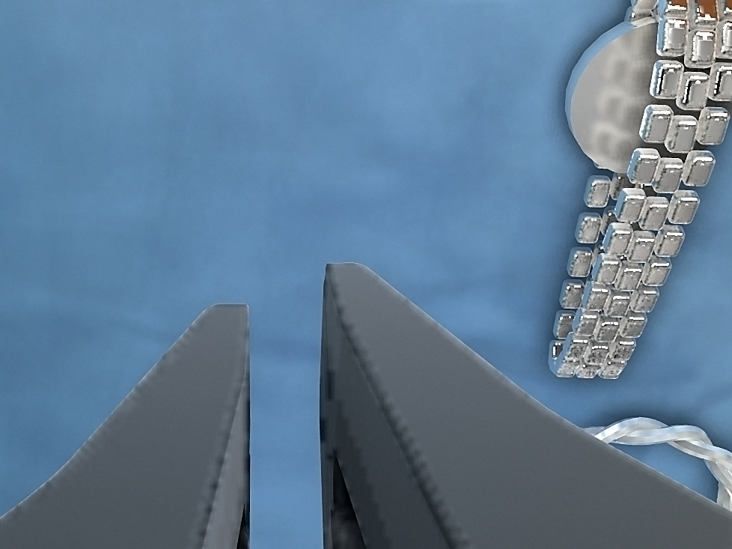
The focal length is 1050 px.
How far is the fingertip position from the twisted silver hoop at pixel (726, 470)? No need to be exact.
12 cm
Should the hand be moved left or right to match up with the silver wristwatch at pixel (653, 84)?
right
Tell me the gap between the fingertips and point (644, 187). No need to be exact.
8 cm
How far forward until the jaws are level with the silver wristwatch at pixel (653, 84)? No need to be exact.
5 cm
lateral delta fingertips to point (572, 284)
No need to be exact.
right: 4 cm
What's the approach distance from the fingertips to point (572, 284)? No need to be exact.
6 cm
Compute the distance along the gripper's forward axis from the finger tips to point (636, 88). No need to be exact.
6 cm
